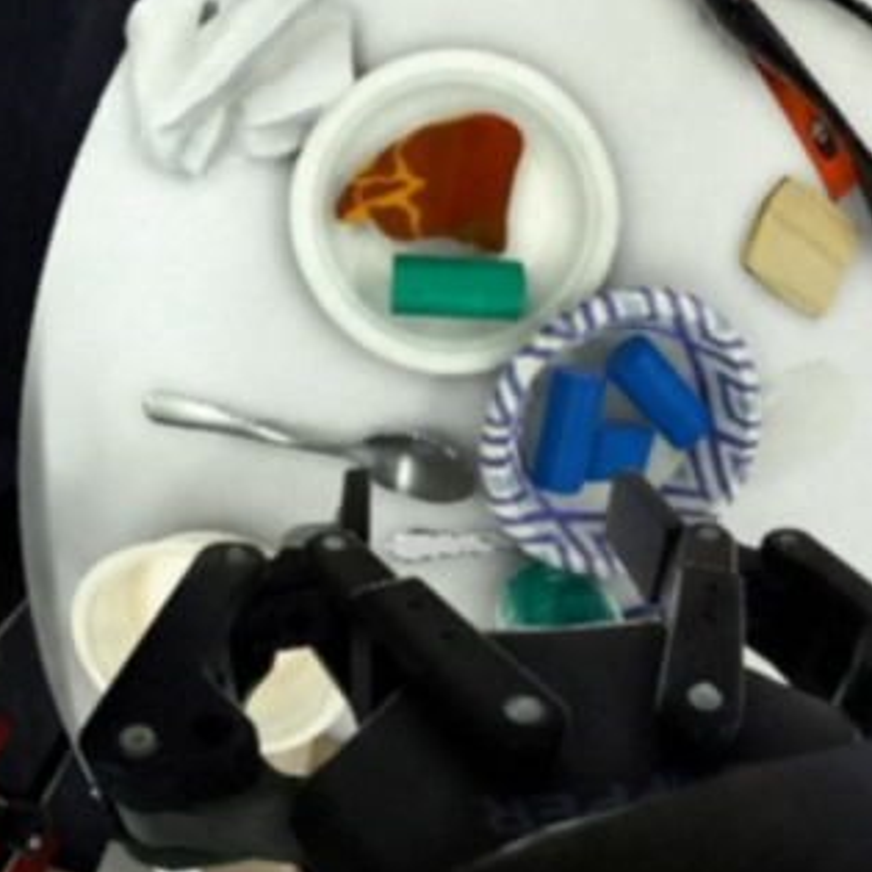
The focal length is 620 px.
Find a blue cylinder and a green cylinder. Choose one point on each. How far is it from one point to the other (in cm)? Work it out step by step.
Blue cylinder: pixel (585, 386), depth ~ 28.1 cm
Green cylinder: pixel (499, 280), depth ~ 27.0 cm
Offset across the image ~ 6.4 cm
Depth offset = 28.1 - 27.0 = 1.1 cm
Straight-line distance = sqrt(offset across the image**2 + depth offset**2) = sqrt(6.4**2 + 1.1**2) = 6.5 cm
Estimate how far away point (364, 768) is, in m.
0.07
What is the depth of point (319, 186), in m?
0.27
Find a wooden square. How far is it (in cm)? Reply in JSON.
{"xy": [809, 275], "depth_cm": 28.8}
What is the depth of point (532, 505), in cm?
30.8
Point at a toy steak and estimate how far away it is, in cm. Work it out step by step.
Pixel: (469, 181)
Edges: (360, 169), (511, 185)
Size in pixels = sqrt((511 - 360)**2 + (185 - 169)**2) = 152 px
Real size ~ 7.0 cm
Depth = focal length * real size / size in pixels = 620 * 7.0 / 152 = 28.6 cm
